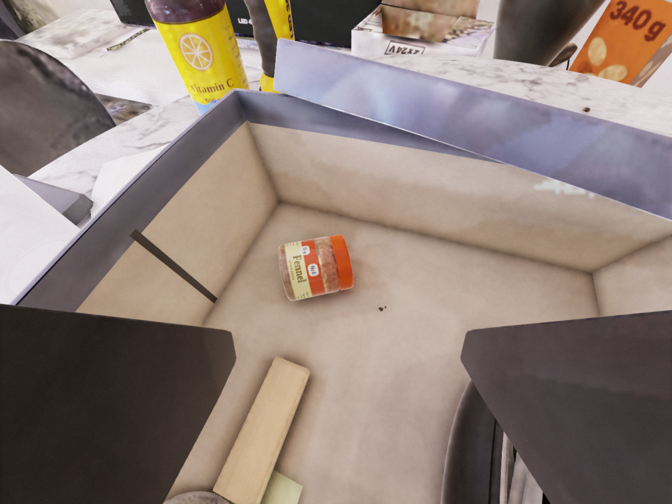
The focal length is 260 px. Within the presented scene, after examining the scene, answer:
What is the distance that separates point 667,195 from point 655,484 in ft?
0.43

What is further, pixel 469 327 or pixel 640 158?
pixel 469 327

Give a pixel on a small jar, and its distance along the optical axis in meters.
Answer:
[305,274], 0.185 meters

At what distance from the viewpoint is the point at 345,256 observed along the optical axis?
18.7 centimetres

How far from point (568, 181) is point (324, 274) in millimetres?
144

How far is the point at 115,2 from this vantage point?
787 millimetres

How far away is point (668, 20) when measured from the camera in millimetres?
360

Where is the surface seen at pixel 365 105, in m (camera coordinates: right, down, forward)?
(0.017, -0.086, 0.150)

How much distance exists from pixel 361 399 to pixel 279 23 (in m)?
0.35

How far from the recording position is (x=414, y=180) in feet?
0.66

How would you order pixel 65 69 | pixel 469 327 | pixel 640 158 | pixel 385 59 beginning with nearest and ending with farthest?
pixel 640 158
pixel 469 327
pixel 385 59
pixel 65 69

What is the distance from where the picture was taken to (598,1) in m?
0.42

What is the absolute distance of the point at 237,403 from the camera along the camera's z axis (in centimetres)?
18.0

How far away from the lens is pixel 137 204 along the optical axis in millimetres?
142

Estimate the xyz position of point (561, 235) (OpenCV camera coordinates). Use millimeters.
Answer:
(172, -13, 197)

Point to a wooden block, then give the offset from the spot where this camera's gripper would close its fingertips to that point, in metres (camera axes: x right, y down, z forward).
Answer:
(282, 383), offset (-0.039, 0.058, 0.090)

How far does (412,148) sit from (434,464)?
204mm

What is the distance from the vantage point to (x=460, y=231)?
0.23m

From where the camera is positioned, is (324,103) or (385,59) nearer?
(324,103)
